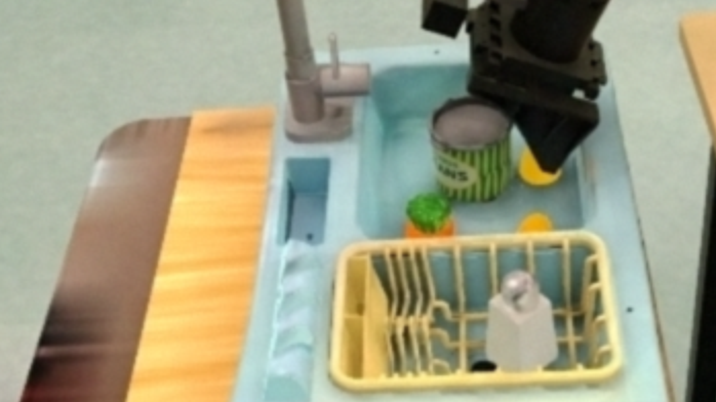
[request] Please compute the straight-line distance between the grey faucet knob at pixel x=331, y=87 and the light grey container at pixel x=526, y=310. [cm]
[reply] 24.8 centimetres
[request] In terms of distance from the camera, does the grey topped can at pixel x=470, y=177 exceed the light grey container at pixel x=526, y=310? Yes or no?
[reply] yes
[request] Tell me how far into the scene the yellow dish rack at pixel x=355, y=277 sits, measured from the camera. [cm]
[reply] 88.0 centimetres
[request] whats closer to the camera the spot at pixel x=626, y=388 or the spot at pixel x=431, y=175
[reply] the spot at pixel x=626, y=388
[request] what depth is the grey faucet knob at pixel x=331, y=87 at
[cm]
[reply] 95.0 centimetres
